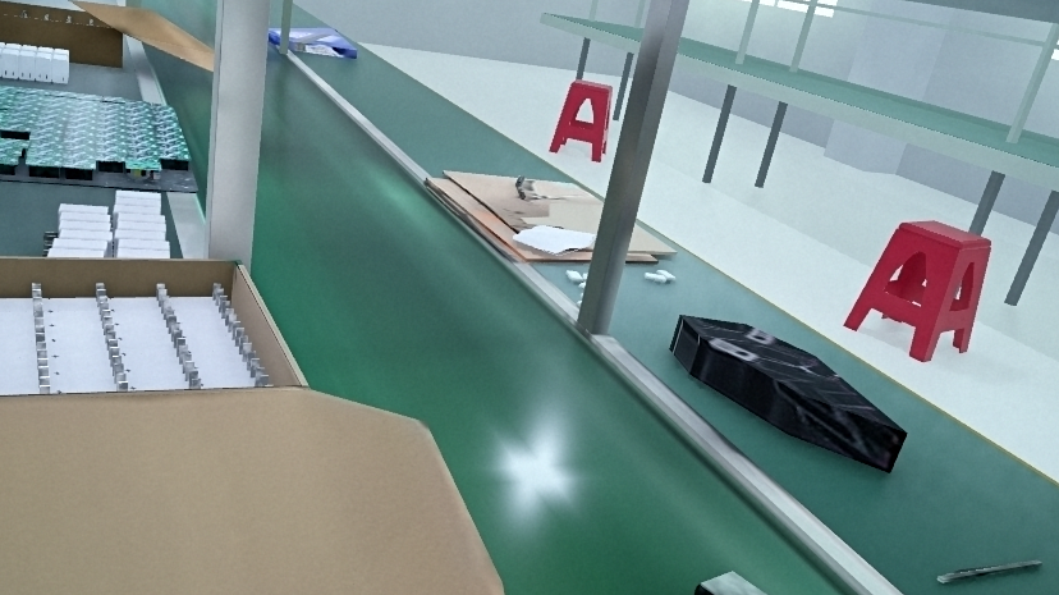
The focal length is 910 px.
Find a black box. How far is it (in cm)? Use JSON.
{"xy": [833, 411], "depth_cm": 87.0}
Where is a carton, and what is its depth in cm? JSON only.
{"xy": [85, 33], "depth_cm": 203.2}
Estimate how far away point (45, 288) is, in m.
0.779
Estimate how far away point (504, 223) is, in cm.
140.2
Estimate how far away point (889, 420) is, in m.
0.864
